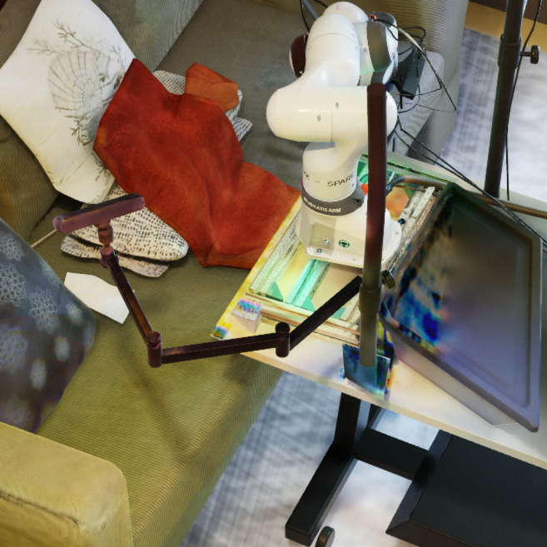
Question: I'd like the distance from the camera to the white pillow at pixel x=71, y=59. Roughly is fine. Tell me briefly.
Answer: Estimated at 14 feet.

Question: Depth to the red blanket at pixel x=142, y=136, please. Roughly is fine. Tell me briefly.
Answer: Maybe 14 feet.

Question: Measure the straight-line distance from the red blanket at pixel x=142, y=136 to the spot at x=283, y=80. Roughly is fine. Tell me briefly.
Answer: Best guess: 2 feet.

